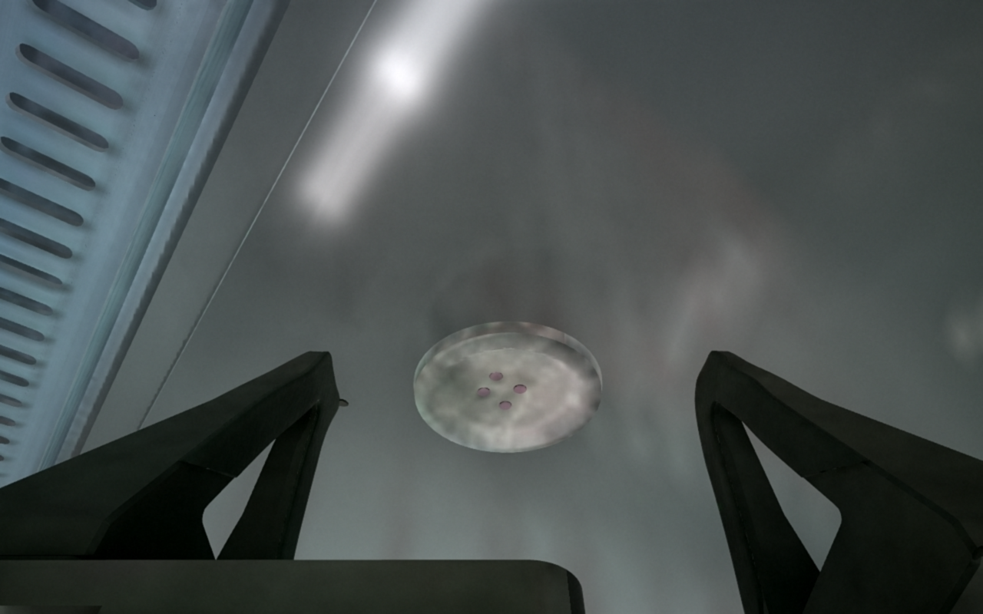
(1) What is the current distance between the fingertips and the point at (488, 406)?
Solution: Around 1.8 centimetres.
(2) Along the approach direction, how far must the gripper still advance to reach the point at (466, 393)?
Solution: Around 0.6 centimetres.
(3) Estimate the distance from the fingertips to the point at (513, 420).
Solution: Around 2.2 centimetres.
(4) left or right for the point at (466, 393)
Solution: Left.
